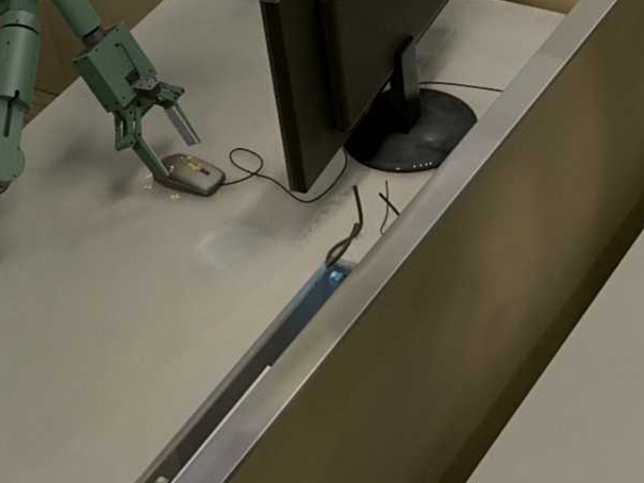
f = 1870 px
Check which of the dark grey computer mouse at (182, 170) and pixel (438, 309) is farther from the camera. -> The dark grey computer mouse at (182, 170).
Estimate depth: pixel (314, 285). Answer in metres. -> Roughly 2.6 metres.
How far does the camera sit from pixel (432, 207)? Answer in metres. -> Roughly 2.3 metres.
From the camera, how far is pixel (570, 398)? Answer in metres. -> Roughly 2.5 metres.
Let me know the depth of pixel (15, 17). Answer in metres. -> Roughly 2.6 metres.
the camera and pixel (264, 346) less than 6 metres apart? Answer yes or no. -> Yes.
